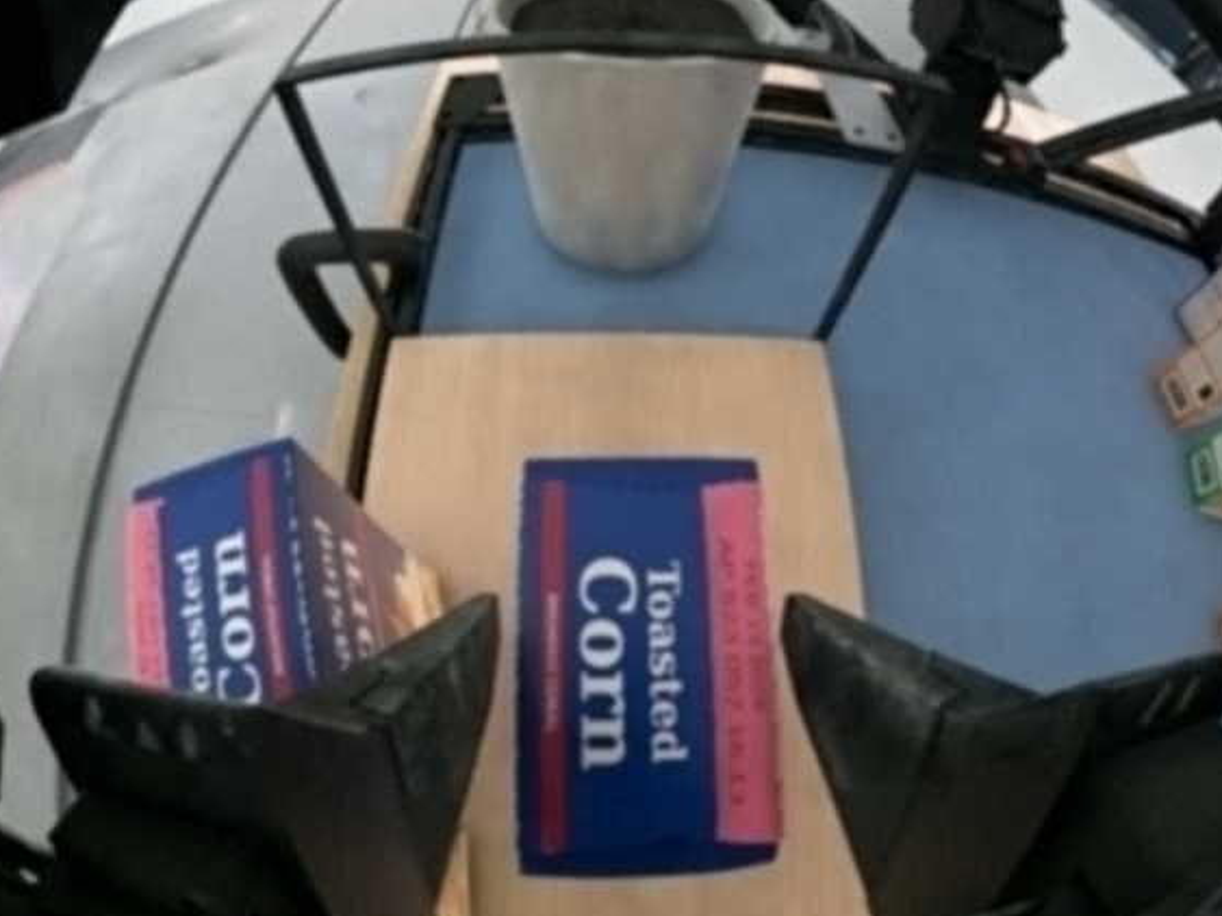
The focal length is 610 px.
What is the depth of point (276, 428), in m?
1.130
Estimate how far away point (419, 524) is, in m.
0.228
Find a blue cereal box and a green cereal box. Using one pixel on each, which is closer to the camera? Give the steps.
Blue cereal box: at (600, 706), depth ≈ 9.3 cm
Green cereal box: at (1218, 474), depth ≈ 26.3 cm
Depths: 9.3 < 26.3
Closer to the camera: blue cereal box
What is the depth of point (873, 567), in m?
0.271
